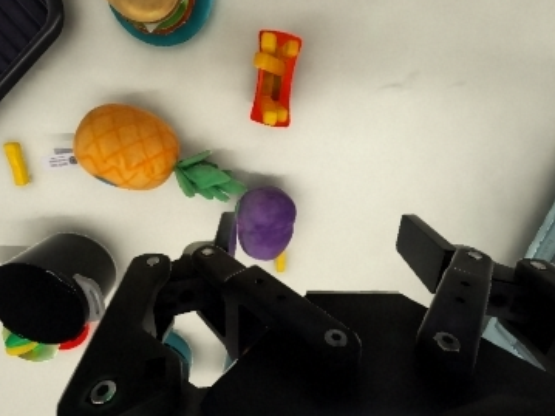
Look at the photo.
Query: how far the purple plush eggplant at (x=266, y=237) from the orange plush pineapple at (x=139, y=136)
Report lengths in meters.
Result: approximately 0.160 meters
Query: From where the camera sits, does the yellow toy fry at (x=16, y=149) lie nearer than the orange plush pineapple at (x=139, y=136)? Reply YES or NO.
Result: NO
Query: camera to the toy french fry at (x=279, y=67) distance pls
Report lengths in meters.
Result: approximately 0.271 meters
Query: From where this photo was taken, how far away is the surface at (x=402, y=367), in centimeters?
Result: approximately 7.4 centimeters
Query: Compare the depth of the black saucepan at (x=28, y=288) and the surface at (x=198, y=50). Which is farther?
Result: the black saucepan at (x=28, y=288)
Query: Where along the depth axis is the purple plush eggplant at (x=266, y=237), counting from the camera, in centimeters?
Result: approximately 32.4 centimeters
